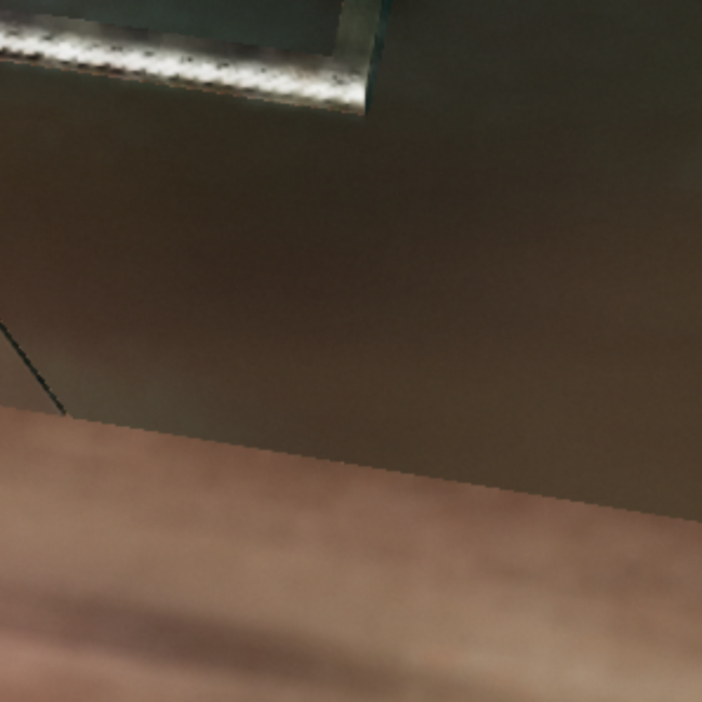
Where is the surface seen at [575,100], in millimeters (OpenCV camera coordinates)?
(58, -65, 837)

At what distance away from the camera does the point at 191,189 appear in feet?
3.214

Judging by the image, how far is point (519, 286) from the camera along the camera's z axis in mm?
1012

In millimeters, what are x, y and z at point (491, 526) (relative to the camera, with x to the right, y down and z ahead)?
(61, 77, 1433)

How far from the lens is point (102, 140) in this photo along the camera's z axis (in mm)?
949

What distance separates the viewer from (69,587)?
56.85 inches

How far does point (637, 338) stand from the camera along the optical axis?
1.044 m

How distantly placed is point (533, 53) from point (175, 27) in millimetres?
97

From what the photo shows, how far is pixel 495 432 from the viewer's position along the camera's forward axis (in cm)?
120.4

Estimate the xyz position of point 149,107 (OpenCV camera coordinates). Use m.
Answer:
(-0.056, -0.068, 0.910)

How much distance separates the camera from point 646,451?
1.188m

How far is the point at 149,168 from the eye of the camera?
967mm

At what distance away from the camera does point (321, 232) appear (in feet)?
3.270

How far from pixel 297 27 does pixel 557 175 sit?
10.8 centimetres

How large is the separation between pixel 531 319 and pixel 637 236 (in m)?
0.112
